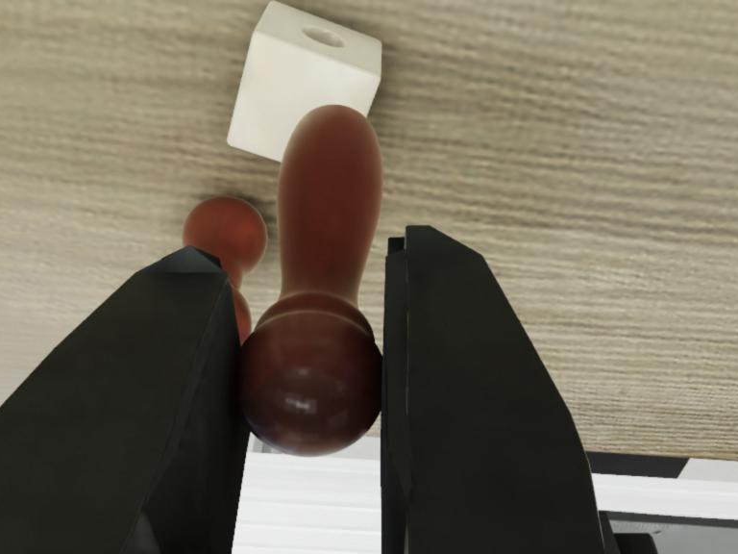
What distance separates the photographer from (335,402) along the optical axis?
0.067m

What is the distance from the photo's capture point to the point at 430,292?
66 mm

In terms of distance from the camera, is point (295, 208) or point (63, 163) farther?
point (63, 163)

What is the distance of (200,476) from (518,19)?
0.476 ft

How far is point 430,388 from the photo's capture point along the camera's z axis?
0.055 meters

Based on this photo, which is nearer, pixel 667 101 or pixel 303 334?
pixel 303 334

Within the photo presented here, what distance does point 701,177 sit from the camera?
18.8cm

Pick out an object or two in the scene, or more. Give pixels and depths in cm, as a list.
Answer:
- slim red wooden pin (302, 352): 6.7 cm

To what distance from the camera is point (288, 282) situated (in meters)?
0.083

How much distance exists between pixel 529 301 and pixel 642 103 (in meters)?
0.074

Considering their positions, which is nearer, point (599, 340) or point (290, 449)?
point (290, 449)

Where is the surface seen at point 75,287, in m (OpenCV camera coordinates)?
(-0.100, 0.003, 0.214)

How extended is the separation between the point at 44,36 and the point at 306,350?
0.471 ft

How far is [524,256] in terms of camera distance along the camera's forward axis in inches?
8.10

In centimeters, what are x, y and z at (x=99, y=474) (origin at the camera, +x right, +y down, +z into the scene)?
(-2.0, 1.5, 4.7)

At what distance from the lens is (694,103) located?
175 millimetres

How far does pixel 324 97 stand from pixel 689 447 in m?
0.220

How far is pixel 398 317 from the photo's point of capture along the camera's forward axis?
0.064m
